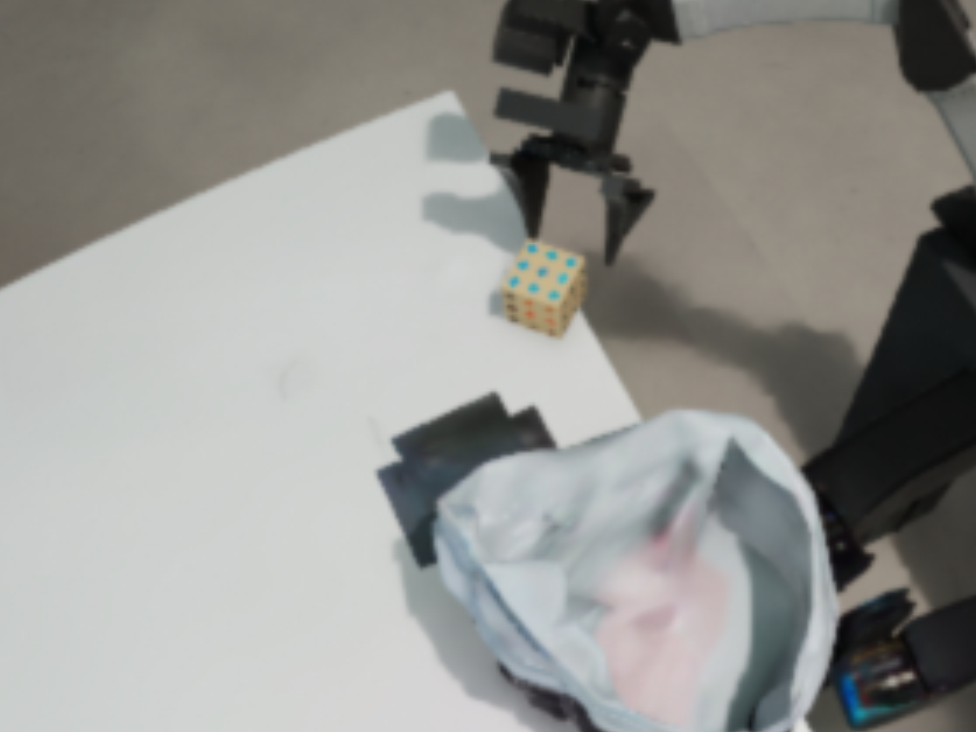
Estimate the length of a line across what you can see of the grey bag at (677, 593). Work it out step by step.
Actual size ≈ 25.7 cm
Edge pixels: (490, 646), (828, 552)
Apparent size = √((828 - 490)² + (646 - 552)²) = 351 px
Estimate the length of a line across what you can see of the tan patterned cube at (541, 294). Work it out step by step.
Actual size ≈ 7.8 cm
Edge pixels: (530, 328), (557, 249)
Apparent size = √((557 - 530)² + (328 - 249)²) = 83 px
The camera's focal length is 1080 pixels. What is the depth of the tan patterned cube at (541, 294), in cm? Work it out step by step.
Distance = focal length · actual size / apparent size = 1080 · 7.8 / 83 = 101.5 cm
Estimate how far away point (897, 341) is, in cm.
128.1
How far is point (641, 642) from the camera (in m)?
0.873
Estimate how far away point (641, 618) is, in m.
0.874
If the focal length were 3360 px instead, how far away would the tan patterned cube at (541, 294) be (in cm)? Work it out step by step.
Distance = focal length · actual size / apparent size = 3360 · 7.8 / 83 = 315.8 cm
